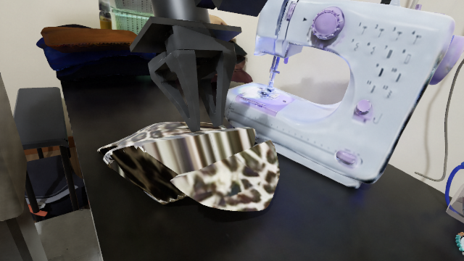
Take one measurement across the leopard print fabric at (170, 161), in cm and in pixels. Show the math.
Physical span ≈ 18.5 cm
Opposite edges: (102, 155), (279, 171)
Span in the image = √((279 - 102)² + (171 - 155)²) = 178 px
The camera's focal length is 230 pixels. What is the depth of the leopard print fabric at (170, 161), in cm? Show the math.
Distance from the camera = focal length × physical span / span in the image = 230 × 18.5 / 178 = 23.9 cm
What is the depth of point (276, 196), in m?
0.29
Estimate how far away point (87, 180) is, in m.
0.27
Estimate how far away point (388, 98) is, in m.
0.27
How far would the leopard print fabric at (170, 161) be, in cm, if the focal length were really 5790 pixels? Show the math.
Distance from the camera = focal length × physical span / span in the image = 5790 × 18.5 / 178 = 601.8 cm
